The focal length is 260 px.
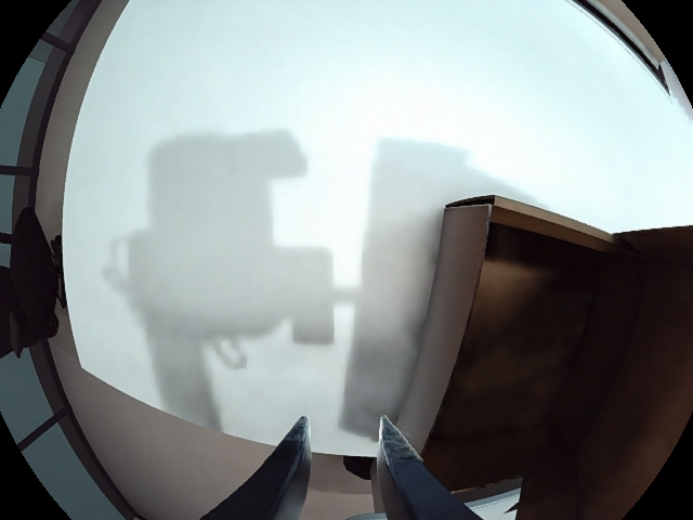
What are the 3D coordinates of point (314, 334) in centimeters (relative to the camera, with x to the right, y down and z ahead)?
(-2.2, 5.1, 17.5)

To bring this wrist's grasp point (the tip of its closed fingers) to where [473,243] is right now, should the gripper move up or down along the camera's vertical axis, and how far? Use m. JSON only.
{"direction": "up", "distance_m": 0.069}

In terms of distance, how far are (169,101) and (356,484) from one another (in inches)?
67.91

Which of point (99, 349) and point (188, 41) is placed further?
point (99, 349)

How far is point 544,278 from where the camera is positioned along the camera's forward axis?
0.549 ft

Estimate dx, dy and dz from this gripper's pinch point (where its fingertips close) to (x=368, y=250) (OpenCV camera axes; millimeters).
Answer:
(15, -66, 85)

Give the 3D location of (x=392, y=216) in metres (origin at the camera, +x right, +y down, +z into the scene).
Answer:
(0.029, -0.028, 0.163)

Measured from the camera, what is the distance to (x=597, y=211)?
161mm

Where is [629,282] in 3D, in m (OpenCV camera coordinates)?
(0.245, 0.019, 0.128)

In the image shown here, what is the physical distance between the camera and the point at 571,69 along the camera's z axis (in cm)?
14.1

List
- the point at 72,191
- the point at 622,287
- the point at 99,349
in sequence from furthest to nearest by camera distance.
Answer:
the point at 99,349
the point at 72,191
the point at 622,287

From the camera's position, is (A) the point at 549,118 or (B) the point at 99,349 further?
(B) the point at 99,349

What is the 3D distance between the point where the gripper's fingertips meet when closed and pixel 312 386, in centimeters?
10.8

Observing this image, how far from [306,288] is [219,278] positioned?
0.064 metres

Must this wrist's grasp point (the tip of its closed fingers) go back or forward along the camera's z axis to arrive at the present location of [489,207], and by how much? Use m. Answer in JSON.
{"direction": "forward", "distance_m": 0.021}

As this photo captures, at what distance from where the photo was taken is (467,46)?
14.3cm

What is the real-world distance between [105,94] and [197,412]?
33.0 cm

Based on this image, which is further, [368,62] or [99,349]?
[99,349]

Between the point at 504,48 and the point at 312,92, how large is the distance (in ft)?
0.568

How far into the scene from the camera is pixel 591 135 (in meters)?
0.151

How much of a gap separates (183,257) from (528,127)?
0.936 ft

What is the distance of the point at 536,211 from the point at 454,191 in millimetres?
66

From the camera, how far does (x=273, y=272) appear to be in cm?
16.8

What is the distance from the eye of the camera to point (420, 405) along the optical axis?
0.144 meters

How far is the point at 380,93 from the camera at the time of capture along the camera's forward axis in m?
0.152

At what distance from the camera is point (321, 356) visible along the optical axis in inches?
6.97

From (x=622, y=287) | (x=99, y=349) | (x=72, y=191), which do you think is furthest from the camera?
(x=99, y=349)
